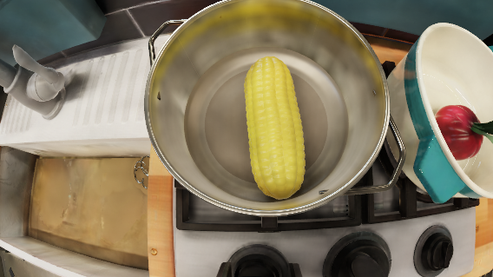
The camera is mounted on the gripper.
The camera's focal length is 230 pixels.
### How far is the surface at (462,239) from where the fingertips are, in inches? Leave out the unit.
7.9

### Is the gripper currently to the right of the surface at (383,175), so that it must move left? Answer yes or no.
no

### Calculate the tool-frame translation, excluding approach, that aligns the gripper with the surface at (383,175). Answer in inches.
right by 4.0 and up by 2.7

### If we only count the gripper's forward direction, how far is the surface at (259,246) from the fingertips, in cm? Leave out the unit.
1.3

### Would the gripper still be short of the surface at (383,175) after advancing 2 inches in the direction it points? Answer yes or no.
no

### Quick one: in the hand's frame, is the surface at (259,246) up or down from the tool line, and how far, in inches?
up by 0.7

